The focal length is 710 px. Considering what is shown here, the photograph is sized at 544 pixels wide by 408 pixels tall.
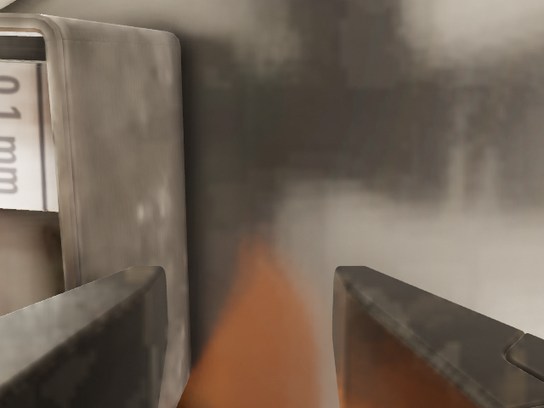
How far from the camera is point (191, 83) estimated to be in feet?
0.518

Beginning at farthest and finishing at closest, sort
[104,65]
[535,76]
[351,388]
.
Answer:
1. [535,76]
2. [104,65]
3. [351,388]

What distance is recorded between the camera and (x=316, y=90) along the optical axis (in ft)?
0.509

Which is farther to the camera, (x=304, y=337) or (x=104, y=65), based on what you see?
(x=304, y=337)

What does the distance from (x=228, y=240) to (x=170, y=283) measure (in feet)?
0.073

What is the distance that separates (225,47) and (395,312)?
101mm

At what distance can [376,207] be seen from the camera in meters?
0.159

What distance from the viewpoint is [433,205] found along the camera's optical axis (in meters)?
0.158

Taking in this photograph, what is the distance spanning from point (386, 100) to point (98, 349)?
10.5cm

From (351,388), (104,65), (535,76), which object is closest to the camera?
(351,388)

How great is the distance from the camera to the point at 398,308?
0.069m

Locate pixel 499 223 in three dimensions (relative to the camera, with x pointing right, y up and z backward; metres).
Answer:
(0.050, -0.004, -0.157)

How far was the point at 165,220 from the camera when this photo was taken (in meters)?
0.142

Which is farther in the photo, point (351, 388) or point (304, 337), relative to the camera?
point (304, 337)

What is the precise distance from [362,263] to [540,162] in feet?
0.144

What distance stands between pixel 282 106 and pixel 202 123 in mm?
18

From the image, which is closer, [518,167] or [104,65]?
[104,65]

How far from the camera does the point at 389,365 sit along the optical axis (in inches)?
2.53

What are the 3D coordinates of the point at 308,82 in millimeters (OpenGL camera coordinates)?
(8, 26, -155)

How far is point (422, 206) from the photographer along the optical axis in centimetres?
15.8

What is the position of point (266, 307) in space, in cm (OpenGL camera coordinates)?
(-0.1, -2.4, -16.7)

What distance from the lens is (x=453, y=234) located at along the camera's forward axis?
6.24 inches
